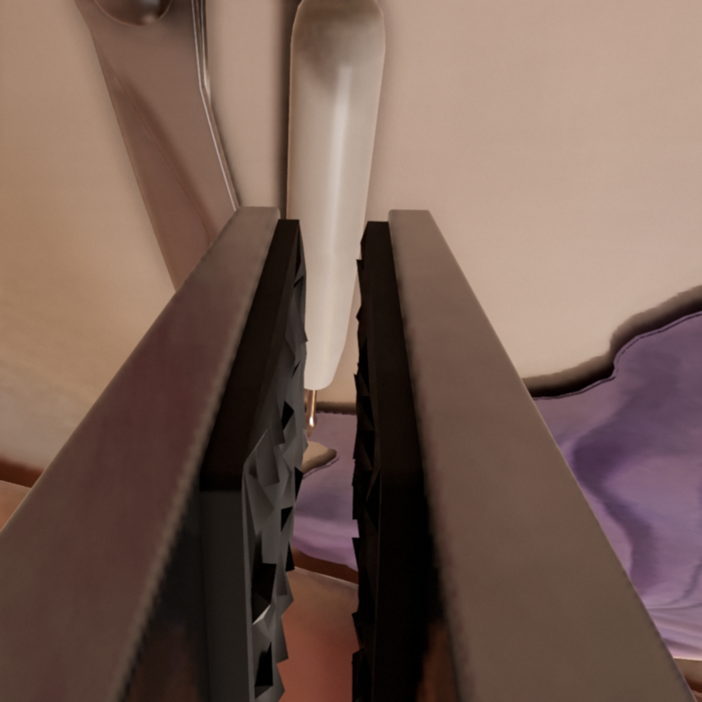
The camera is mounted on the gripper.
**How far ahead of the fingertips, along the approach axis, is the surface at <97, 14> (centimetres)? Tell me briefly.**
Close to 2.2 cm.

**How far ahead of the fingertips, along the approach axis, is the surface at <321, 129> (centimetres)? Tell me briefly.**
Close to 2.3 cm.

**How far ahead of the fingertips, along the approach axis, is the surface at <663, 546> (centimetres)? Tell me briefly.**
Close to 6.8 cm.

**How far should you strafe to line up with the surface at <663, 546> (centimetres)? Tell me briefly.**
7.0 cm right or so.

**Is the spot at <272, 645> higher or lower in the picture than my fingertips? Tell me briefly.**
The spot at <272, 645> is lower in the picture.

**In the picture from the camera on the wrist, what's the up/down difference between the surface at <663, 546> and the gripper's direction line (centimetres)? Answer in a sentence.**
Moving 8.1 cm down aligns it.

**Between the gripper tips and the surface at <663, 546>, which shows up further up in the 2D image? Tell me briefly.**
In the 2D image, the gripper tips appear further up.

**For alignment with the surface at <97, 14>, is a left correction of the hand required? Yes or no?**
yes

